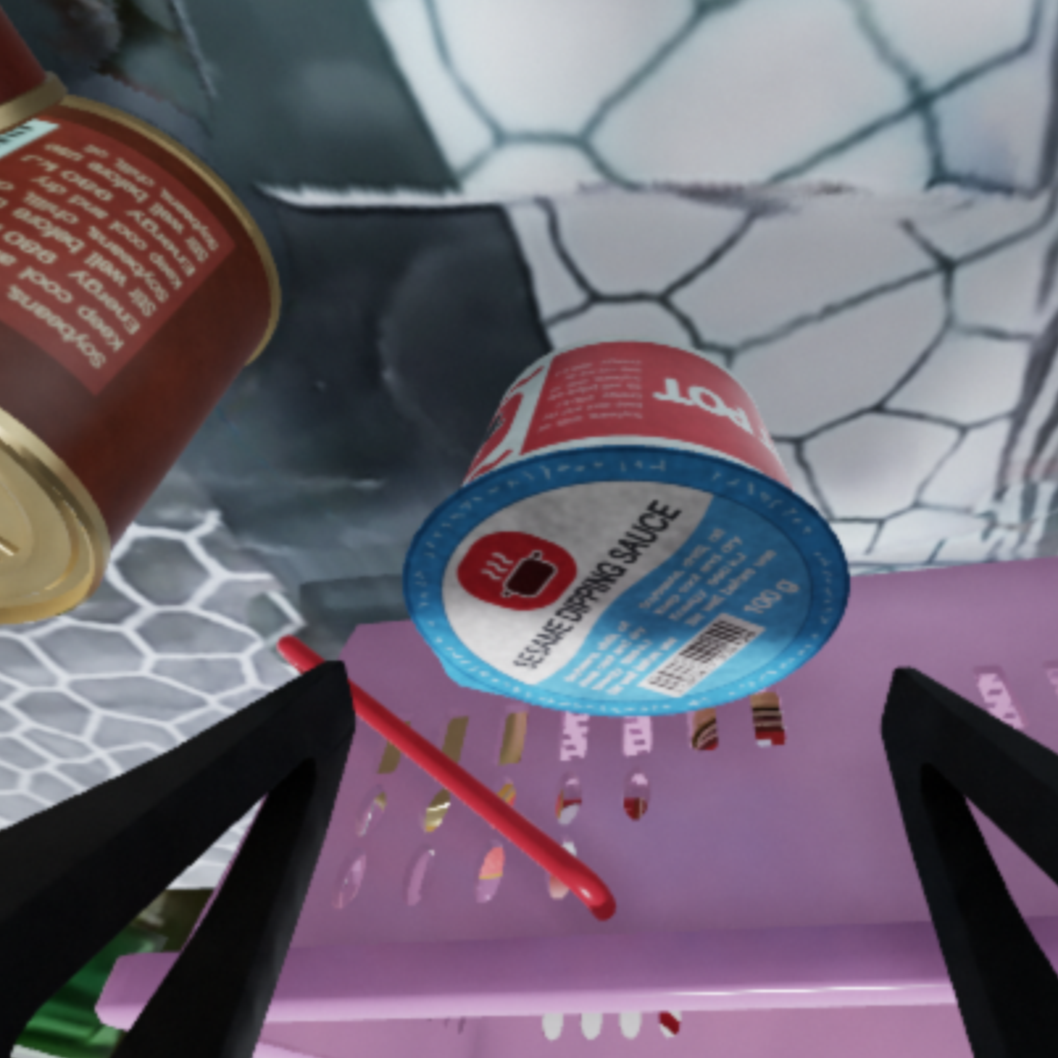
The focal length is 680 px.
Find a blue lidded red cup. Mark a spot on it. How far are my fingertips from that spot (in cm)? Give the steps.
Where the fingertips would meet: at (620, 696), depth ~ 11.4 cm
Blue lidded red cup: at (564, 582), depth ~ 12.1 cm
Ahead = object depth - fingertip depth = 12.1 - 11.4 = 0.7 cm
Right of the fingertips ~ -1.0 cm
Down from the fingertips ~ -1.7 cm
Total distance = sqrt(ahead**2 + right**2 + down**2) = sqrt(0.7**2 + (-1.0)**2 + (-1.7)**2) = 2.1 cm
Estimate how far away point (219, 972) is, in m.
0.08
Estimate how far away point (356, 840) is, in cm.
15.7
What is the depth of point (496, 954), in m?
0.13
